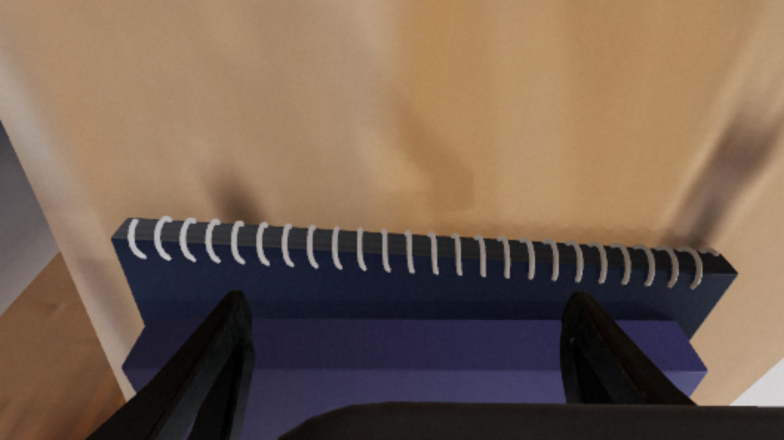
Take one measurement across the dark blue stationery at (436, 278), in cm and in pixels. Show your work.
True span ≈ 21.4 cm
Endpoints: (123, 270), (729, 286)
Span in pixels = √((729 − 123)² + (286 − 270)²) = 606 px
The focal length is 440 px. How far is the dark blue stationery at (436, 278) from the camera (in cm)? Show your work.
Depth = focal length × true span / span in pixels = 440 × 21.4 / 606 = 15.5 cm
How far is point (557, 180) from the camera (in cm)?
14.3
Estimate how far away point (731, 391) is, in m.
0.22
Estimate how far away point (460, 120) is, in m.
0.13
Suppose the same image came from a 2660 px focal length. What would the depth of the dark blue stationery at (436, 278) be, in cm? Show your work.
Depth = focal length × true span / span in pixels = 2660 × 21.4 / 606 = 93.9 cm
